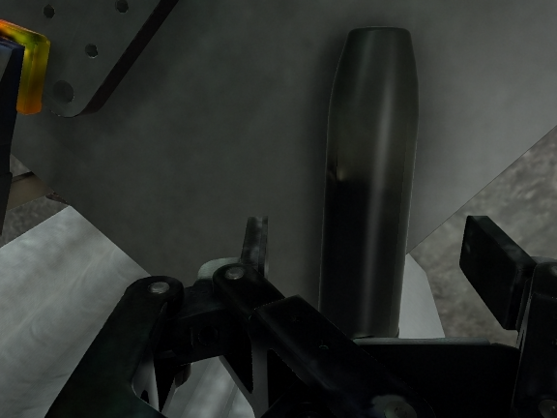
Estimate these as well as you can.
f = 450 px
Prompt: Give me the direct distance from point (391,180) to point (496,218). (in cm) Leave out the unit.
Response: 110.8

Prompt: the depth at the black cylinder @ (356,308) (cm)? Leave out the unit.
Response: 20.1

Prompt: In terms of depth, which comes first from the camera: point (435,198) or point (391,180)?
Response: point (391,180)

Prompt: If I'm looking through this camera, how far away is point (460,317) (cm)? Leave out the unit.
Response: 125.3

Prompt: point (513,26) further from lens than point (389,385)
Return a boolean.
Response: True

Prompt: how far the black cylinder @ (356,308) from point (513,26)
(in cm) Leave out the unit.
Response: 14.0

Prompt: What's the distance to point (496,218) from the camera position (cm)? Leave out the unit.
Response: 116.4

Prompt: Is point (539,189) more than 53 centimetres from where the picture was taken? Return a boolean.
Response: True

